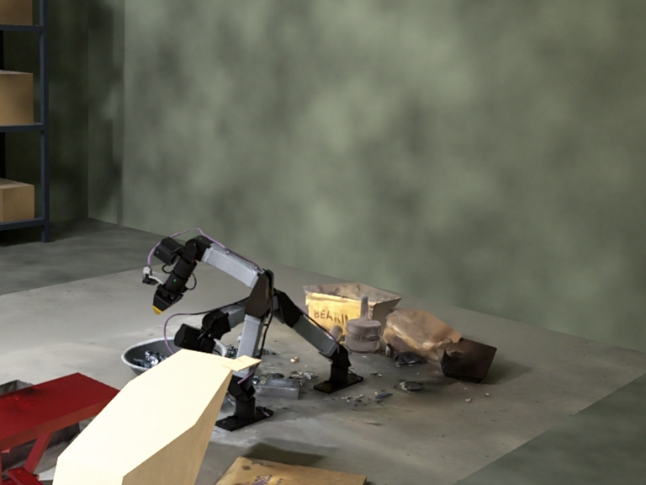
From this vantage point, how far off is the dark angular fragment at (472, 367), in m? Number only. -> 3.56
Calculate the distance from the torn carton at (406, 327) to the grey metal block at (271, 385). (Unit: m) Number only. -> 0.73
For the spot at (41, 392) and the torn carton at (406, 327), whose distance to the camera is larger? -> torn carton at (406, 327)
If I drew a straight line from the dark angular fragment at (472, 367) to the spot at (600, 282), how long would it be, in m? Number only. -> 0.82
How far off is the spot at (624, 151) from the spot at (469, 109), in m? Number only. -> 0.72
